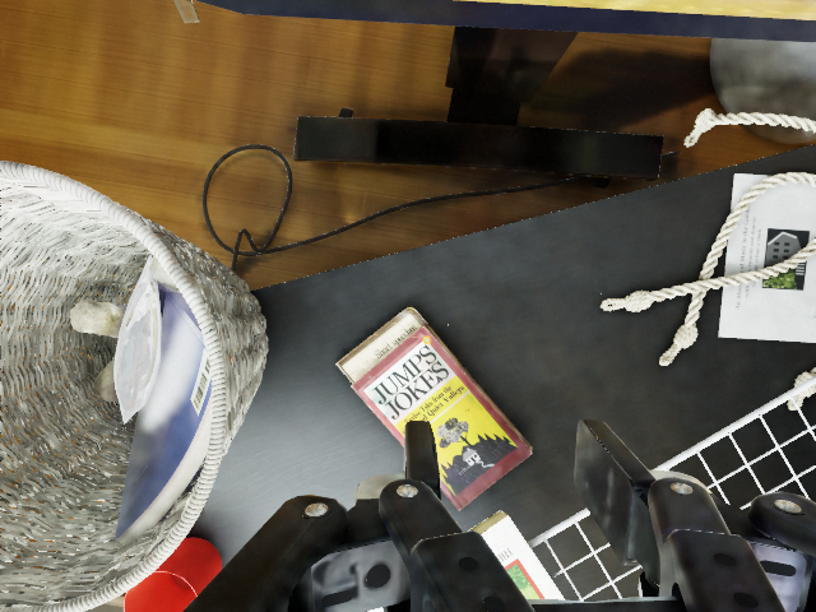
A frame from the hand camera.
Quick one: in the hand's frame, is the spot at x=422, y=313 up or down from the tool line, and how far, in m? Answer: 0.051 metres down.
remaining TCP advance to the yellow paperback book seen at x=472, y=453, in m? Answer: 0.396 metres.
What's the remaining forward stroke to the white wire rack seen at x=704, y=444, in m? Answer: 0.241 metres.
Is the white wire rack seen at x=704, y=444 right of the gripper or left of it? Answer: Right.
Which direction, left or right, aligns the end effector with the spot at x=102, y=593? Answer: Left.
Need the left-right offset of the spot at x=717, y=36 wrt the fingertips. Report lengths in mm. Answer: 204 millimetres to the right.
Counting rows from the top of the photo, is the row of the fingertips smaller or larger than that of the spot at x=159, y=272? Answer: Larger.
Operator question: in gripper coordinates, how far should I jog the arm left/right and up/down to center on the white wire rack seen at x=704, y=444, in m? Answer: 0.204 metres to the right, then 0.112 metres down.
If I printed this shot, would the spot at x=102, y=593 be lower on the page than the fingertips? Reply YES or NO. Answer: YES.
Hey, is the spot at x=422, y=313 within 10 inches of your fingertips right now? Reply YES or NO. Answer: NO.
